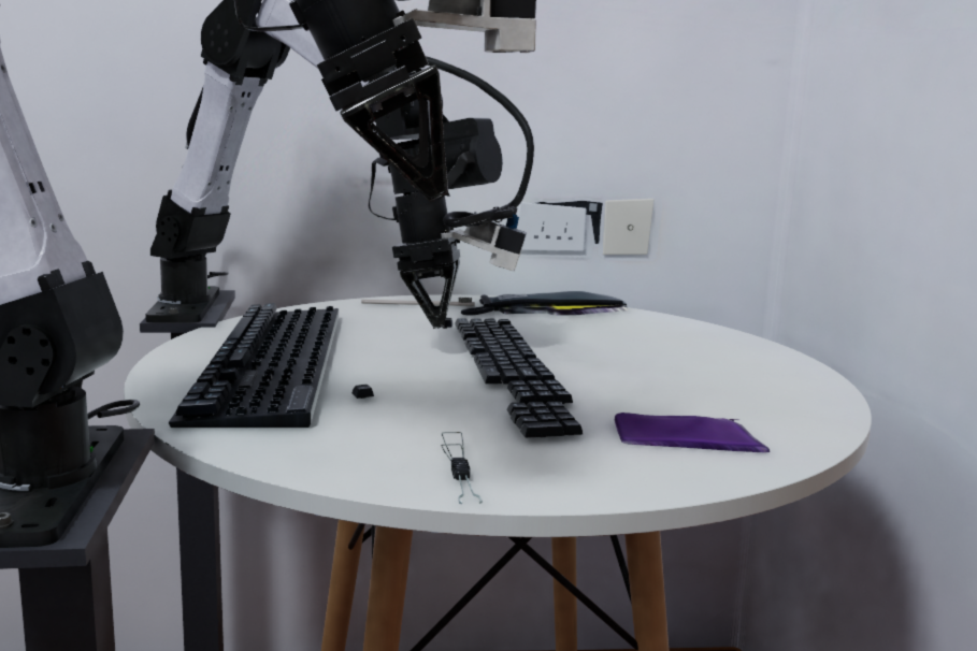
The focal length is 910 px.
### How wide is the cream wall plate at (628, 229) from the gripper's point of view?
approximately 8 centimetres

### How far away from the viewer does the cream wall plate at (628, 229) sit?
approximately 146 centimetres

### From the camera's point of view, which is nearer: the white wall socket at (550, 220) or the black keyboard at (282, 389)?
the black keyboard

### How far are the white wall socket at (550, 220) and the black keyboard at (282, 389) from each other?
approximately 69 centimetres

